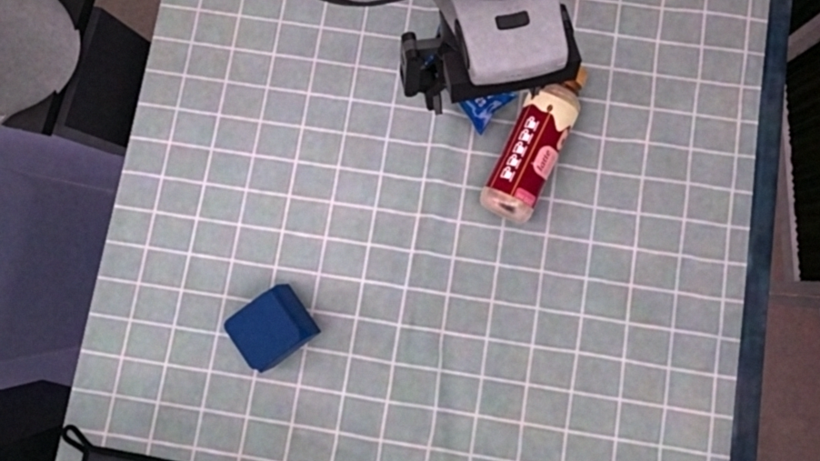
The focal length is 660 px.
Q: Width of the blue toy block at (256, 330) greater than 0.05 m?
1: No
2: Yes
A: 2
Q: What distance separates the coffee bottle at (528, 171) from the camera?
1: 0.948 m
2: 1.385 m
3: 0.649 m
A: 3
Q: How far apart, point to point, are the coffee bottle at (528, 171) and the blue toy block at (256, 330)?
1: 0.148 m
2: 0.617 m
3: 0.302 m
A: 3
